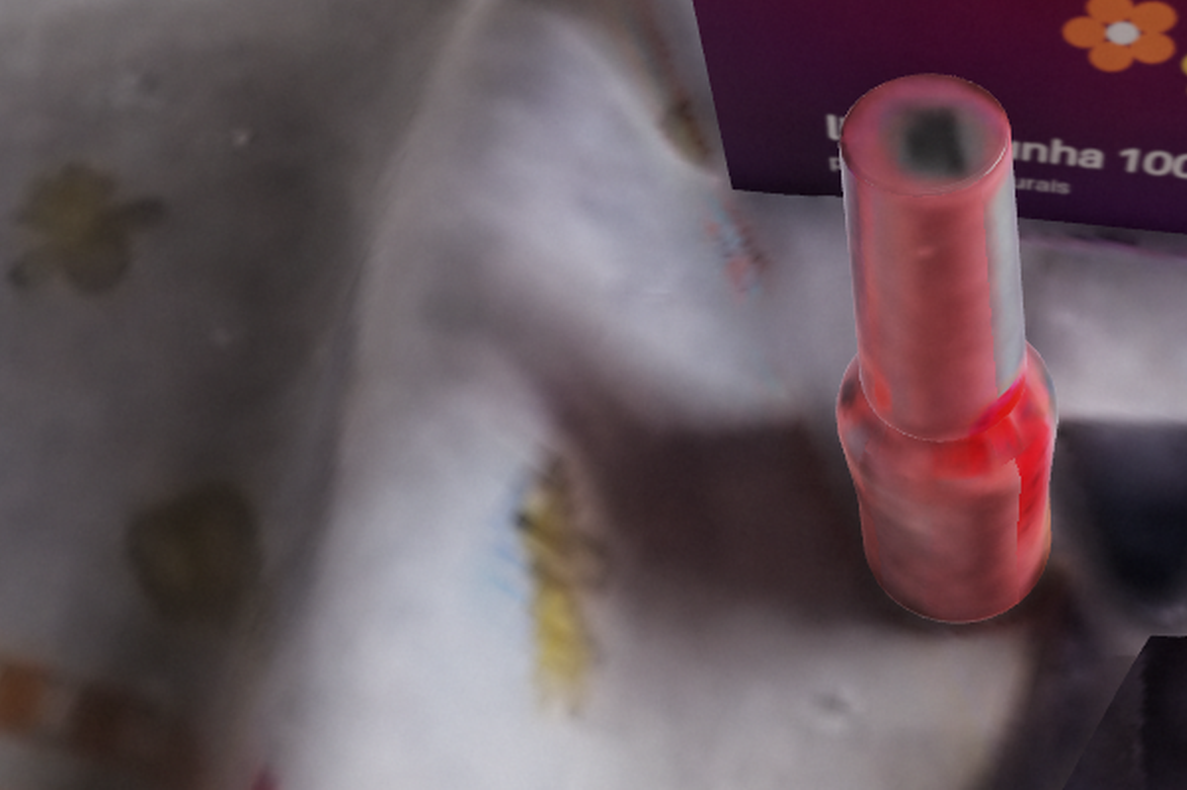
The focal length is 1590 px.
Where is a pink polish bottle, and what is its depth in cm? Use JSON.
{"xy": [974, 510], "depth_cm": 16.0}
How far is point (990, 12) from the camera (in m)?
0.18
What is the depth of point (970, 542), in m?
0.17
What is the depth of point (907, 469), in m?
0.16
